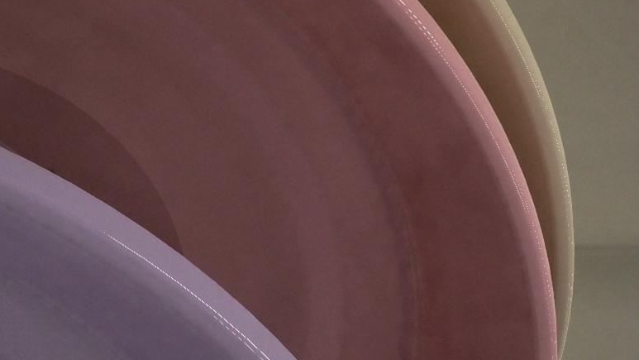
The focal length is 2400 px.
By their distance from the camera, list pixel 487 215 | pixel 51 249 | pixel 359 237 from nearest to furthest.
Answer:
pixel 51 249 → pixel 487 215 → pixel 359 237

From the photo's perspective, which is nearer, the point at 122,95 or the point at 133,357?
the point at 133,357

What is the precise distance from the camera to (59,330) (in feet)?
0.924

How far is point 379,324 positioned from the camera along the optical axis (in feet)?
1.240

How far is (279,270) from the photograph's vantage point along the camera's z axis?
1.240ft

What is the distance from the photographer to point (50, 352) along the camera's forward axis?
284 mm

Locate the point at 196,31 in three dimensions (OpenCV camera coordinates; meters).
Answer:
(-0.018, -0.022, 0.354)

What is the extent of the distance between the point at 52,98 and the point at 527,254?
0.077 meters

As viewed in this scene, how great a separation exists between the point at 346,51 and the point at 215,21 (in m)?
0.021

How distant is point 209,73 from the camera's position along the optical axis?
1.176 feet

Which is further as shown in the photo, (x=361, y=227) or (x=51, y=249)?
(x=361, y=227)

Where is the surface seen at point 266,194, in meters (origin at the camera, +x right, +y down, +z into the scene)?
(-0.008, 0.002, 0.370)

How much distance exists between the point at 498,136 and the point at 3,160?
0.341ft

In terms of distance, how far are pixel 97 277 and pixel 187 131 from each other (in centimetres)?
10.6

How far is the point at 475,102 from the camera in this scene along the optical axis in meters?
0.334

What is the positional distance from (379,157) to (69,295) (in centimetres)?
9.5

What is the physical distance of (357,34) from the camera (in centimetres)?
34.0

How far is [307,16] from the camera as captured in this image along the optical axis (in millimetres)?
345

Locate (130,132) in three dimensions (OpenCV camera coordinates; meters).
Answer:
(-0.029, -0.007, 0.368)

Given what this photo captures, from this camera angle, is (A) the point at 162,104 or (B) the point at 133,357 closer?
(B) the point at 133,357

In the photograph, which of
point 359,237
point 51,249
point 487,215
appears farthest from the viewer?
point 359,237

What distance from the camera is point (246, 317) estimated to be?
0.261m

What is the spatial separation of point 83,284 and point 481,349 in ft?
0.364
